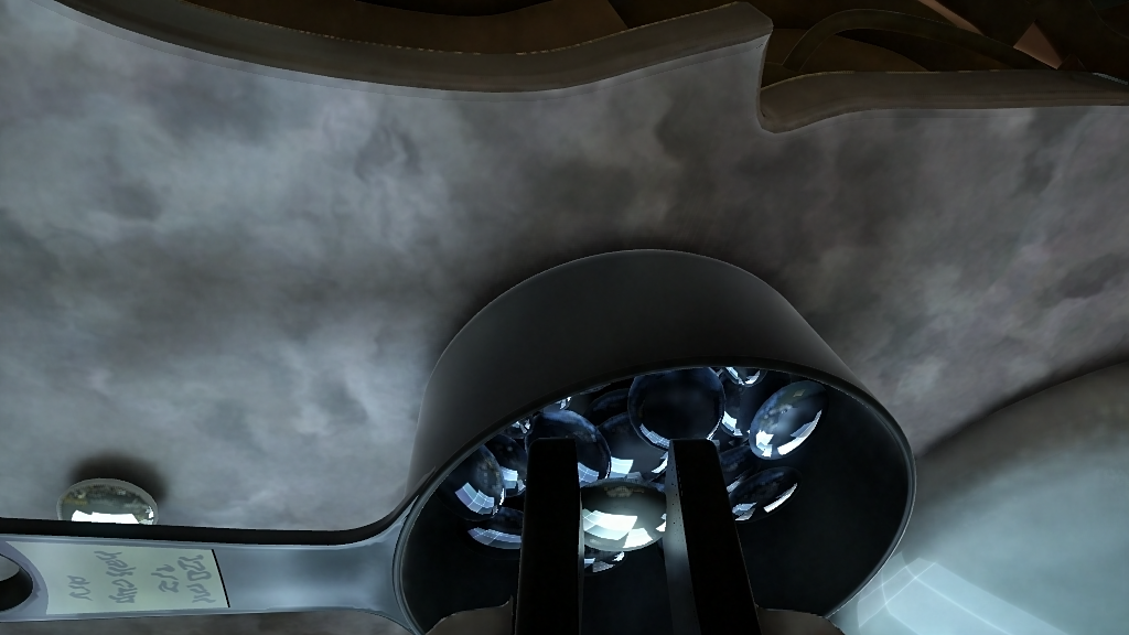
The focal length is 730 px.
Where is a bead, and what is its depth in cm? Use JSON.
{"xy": [778, 420], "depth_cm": 13.0}
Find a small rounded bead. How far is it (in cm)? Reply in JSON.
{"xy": [620, 512], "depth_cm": 11.1}
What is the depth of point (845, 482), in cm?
14.1
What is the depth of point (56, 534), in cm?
10.3
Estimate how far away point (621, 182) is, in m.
0.123
